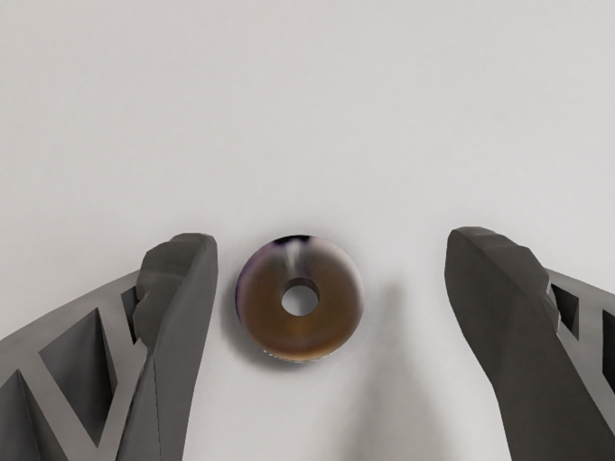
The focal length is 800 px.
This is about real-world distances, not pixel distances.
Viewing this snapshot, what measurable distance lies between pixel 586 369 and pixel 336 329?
5.6 centimetres

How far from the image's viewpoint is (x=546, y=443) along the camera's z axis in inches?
3.34

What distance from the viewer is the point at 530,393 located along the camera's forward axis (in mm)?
90

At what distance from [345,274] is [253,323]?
17mm

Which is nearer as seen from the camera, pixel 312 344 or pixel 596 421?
pixel 596 421

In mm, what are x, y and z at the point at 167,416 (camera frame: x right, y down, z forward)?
(-15, 21, 88)

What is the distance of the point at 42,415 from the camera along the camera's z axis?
72 millimetres

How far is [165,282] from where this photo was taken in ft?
0.31

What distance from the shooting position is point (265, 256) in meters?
0.13

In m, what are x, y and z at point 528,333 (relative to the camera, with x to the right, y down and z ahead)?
(0.025, 0.012, 0.090)

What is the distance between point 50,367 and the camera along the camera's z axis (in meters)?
0.08

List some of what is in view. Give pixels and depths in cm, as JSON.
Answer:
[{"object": "brown ring", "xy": [333, 328], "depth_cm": 12.9}]

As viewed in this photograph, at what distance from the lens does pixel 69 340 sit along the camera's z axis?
86 millimetres

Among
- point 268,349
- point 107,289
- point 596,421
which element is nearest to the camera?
point 596,421

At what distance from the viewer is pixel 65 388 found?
0.09 meters

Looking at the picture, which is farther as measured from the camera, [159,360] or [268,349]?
[268,349]
